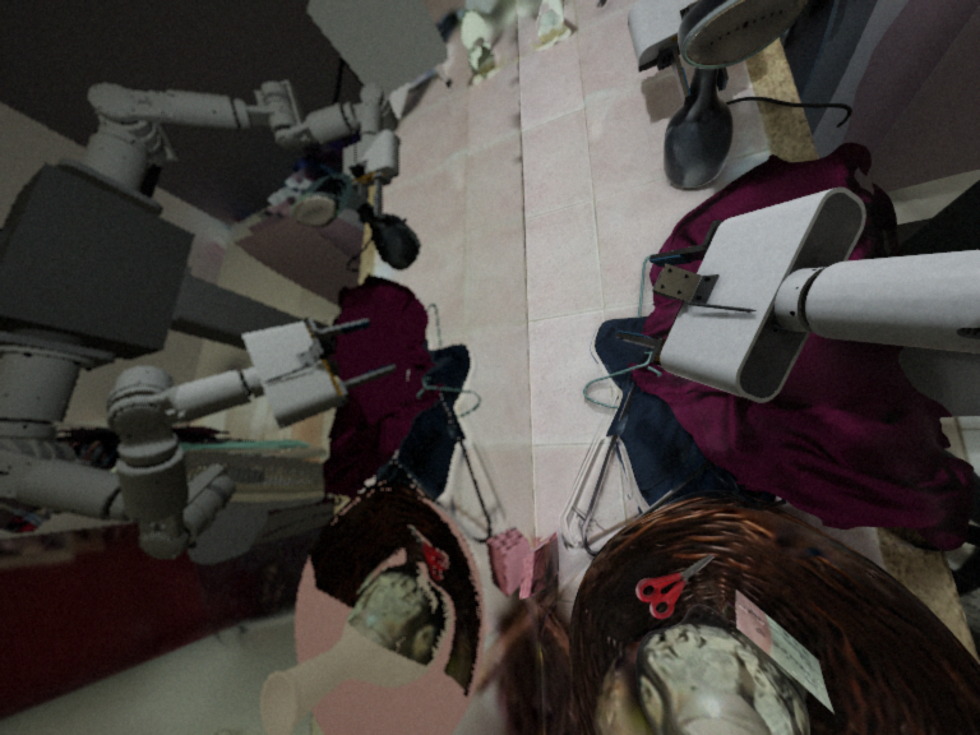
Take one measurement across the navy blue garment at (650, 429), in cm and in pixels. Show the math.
Real span ≈ 10.1 cm
Endpoints: (624, 446), (674, 414)
Apparent span = √((674 - 624)² + (446 - 414)²) = 59 px
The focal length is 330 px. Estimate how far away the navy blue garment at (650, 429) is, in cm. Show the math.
Depth = focal length × real span / apparent span = 330 × 10.1 / 59 = 56.5 cm
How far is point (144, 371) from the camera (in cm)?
14.9
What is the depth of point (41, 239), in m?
0.13
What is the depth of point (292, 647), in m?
0.19
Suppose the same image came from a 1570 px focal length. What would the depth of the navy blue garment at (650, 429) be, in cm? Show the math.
Depth = focal length × real span / apparent span = 1570 × 10.1 / 59 = 268.8 cm
